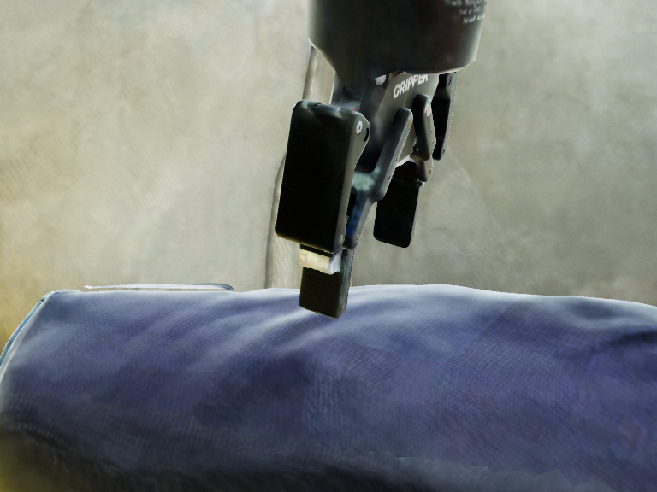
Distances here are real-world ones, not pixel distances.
What is the direct line distance between point (333, 145) and point (224, 407)? Round it.

14 cm

Depth reading at point (132, 428)? Round it.

42 cm

Which sits further from the lens, point (133, 246) or point (333, 145)?

Point (133, 246)

depth from camera for point (224, 407)
Round it.

40 cm

